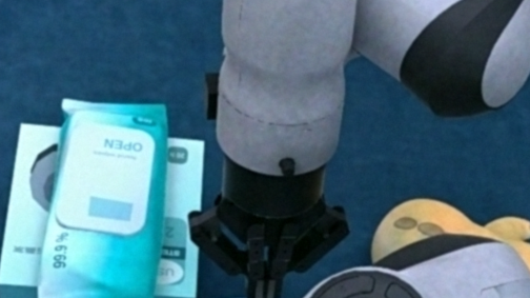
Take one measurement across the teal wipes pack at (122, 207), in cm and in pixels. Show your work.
Physical size ≈ 9.5 cm
Opposite edges: (50, 203), (165, 210)
Size in the image = sqrt((165 - 50)^2 + (210 - 203)^2) = 115 px
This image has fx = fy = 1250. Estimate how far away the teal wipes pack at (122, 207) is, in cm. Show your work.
Depth = focal length * physical size / size in the image = 1250 * 9.5 / 115 = 103.3 cm
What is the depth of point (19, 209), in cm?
106.8
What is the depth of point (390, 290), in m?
0.639
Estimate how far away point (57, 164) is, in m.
1.081
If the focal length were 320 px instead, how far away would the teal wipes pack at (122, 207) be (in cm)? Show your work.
Depth = focal length * physical size / size in the image = 320 * 9.5 / 115 = 26.4 cm
